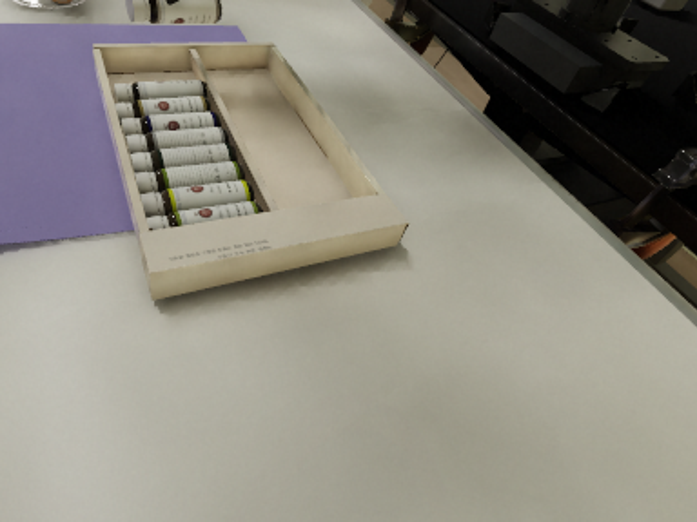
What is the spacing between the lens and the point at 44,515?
0.636 ft

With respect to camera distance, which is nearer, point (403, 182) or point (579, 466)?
point (579, 466)

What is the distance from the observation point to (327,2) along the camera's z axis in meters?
0.683

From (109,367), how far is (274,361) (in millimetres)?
92

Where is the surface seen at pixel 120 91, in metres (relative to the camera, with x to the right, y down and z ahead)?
(-0.195, -0.145, 0.376)

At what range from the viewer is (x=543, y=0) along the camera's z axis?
0.609 meters

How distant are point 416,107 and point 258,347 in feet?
1.173

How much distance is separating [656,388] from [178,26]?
58.1 cm

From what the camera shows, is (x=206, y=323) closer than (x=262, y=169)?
Yes

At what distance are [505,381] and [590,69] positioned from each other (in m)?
0.414

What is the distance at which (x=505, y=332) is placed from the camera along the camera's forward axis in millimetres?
330

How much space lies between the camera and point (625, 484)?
275mm

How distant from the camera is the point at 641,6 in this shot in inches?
37.43

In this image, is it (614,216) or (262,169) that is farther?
(614,216)

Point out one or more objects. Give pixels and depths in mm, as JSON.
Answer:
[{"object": "wooden tray", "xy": [265, 96], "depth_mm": 461}, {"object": "white bottle", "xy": [153, 109], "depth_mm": 369}]

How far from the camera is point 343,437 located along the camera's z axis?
252 mm

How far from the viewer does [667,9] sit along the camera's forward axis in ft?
3.050

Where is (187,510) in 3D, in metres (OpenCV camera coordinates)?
(-0.076, 0.117, 0.210)
